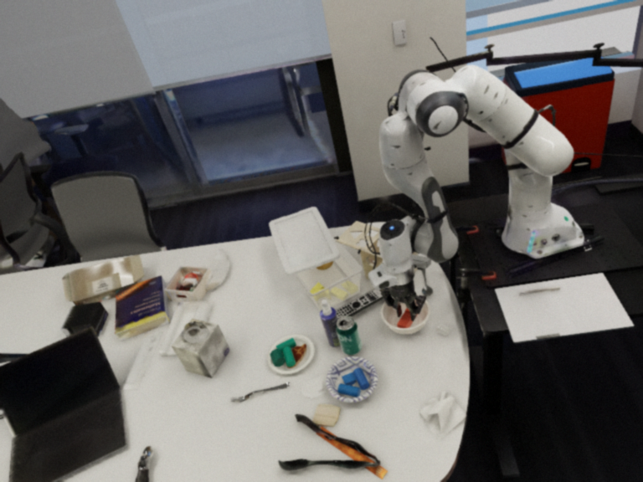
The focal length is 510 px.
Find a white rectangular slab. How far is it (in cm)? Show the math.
Location: (562, 297)
Opposite edges: (504, 316), (618, 300)
Apparent size = √((618 - 504)² + (316 - 300)²) = 115 px
Real size ≈ 29.6 cm
Depth = focal length · real size / apparent size = 510 · 29.6 / 115 = 131.3 cm
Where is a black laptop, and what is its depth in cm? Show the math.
Location: (50, 412)
Opposite edges: (29, 353), (80, 470)
Apparent size = √((80 - 29)² + (470 - 353)²) = 128 px
Real size ≈ 40.7 cm
Depth = focal length · real size / apparent size = 510 · 40.7 / 128 = 162.2 cm
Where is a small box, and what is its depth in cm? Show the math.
Location: (171, 286)
Opposite edges: (167, 284), (208, 284)
Apparent size = 208 - 167 = 41 px
Real size ≈ 15.4 cm
Depth = focal length · real size / apparent size = 510 · 15.4 / 41 = 191.6 cm
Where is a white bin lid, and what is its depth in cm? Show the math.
Location: (292, 243)
Opposite edges: (276, 249), (329, 231)
Apparent size = √((329 - 276)² + (249 - 231)²) = 56 px
Real size ≈ 20.4 cm
Depth = focal length · real size / apparent size = 510 · 20.4 / 56 = 185.8 cm
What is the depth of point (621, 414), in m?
2.028
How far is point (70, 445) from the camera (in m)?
1.529
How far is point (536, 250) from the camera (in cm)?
148.1
